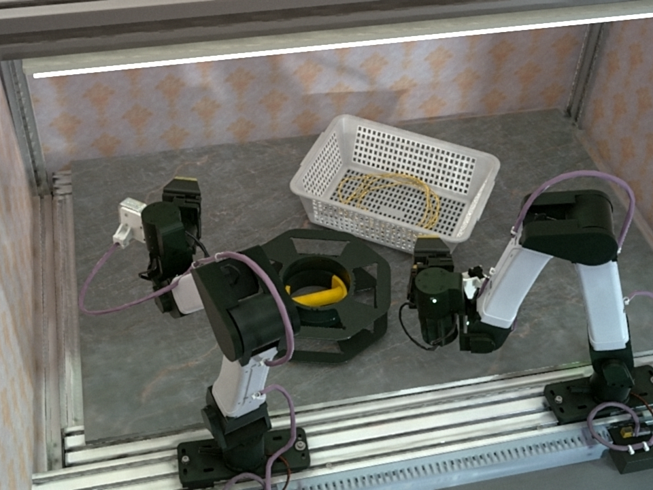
Q: The white plastic basket at pixel (346, 150) and the yellow cable at pixel (422, 183): distance?
A: 0.19 meters
Q: If you stretched a string from the black cable reel at pixel (343, 272) straight to the point at (205, 385), how long would it be?
A: 0.32 meters
Q: How much distance separates the camera from the white plastic basket at pixel (346, 150)?
A: 1.90 meters
Q: From this vantage point, how far off is the black cable reel at pixel (343, 272)?
A: 1.62 meters
Q: How far are the point at (273, 309) and the point at (90, 82) from each other?
A: 0.89 meters
Q: The point at (103, 122) — depth?
A: 1.86 meters
